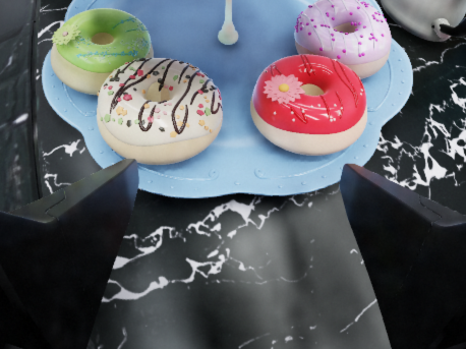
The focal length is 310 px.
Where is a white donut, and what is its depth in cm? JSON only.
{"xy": [180, 124], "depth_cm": 13.9}
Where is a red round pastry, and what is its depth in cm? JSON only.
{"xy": [297, 113], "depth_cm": 14.5}
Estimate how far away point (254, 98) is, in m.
0.168
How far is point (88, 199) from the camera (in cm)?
7.4
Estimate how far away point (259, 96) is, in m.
0.161
